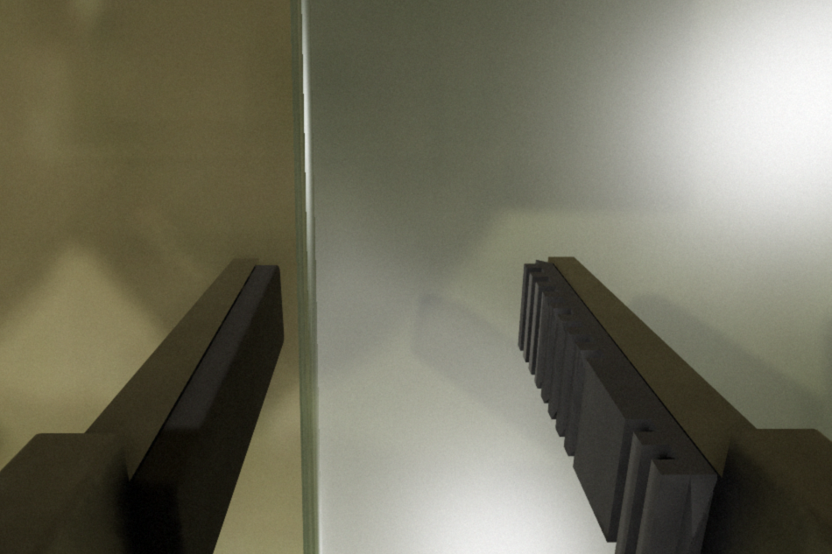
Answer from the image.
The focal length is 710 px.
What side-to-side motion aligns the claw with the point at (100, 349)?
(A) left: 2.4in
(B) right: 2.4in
A
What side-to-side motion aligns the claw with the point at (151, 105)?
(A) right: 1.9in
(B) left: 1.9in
B
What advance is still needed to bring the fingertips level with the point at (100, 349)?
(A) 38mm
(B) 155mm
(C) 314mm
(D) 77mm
A
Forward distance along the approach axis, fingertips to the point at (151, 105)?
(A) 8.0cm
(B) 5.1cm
B
